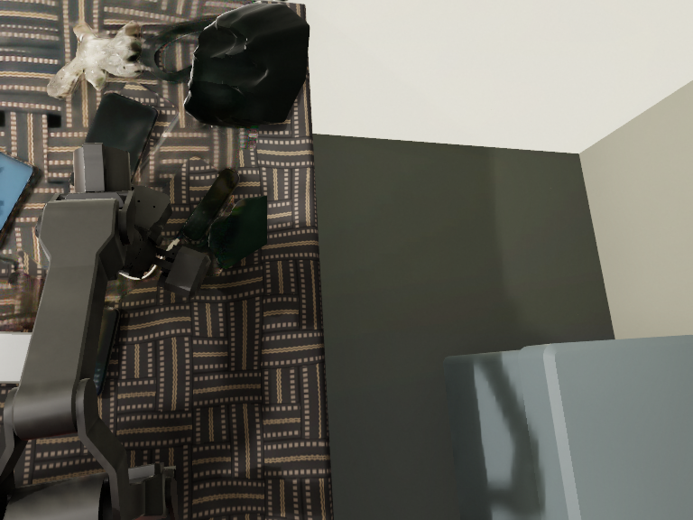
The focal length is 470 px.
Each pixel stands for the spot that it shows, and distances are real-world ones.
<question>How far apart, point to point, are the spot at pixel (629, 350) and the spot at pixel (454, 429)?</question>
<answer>488 millimetres</answer>
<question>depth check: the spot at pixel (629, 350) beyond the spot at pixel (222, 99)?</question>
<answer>Yes</answer>
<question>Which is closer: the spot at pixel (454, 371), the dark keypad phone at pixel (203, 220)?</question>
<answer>The dark keypad phone at pixel (203, 220)</answer>
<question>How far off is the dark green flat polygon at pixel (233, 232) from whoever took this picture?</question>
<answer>741 millimetres</answer>
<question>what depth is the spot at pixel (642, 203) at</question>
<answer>1288 millimetres</answer>
